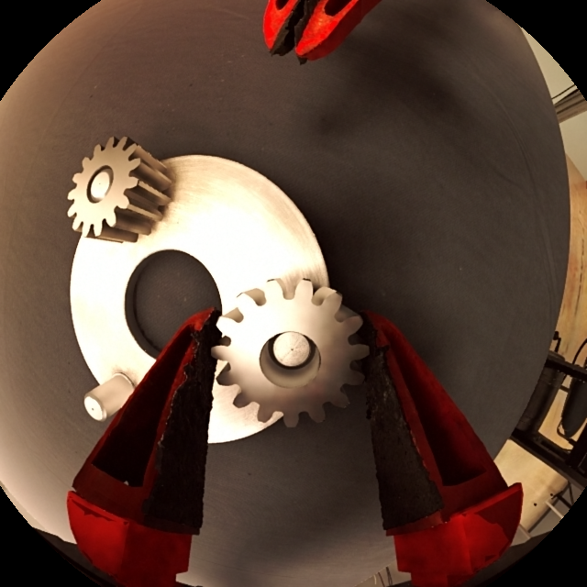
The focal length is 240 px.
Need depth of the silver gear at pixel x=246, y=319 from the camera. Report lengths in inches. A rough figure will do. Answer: 2 in.
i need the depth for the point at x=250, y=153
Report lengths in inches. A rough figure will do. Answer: 4 in.
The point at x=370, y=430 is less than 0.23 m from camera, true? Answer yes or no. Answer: Yes.
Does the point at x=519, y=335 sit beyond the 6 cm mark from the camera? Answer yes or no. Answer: Yes.
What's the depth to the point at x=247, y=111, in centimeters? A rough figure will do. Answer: 9 cm.
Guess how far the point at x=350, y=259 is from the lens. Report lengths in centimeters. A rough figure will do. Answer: 10 cm.
